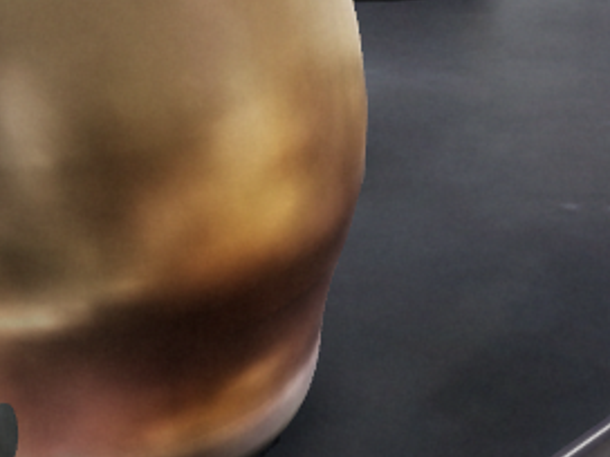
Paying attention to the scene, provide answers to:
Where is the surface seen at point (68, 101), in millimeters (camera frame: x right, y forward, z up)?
(-39, 189, 21)

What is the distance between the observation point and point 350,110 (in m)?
0.233

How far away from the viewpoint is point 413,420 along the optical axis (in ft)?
0.913

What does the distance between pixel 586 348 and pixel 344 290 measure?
0.080m

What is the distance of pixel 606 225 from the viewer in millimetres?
359

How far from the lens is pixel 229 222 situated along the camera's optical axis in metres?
0.209

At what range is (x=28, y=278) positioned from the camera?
20.2 cm

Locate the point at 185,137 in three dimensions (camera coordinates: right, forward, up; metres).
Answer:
(-0.021, 0.198, 0.016)

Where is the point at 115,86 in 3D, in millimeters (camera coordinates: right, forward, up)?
(-32, 190, 24)

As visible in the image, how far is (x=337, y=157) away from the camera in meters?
0.228

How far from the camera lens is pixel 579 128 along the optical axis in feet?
1.402

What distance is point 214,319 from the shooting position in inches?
8.67

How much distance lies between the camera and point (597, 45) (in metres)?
0.506
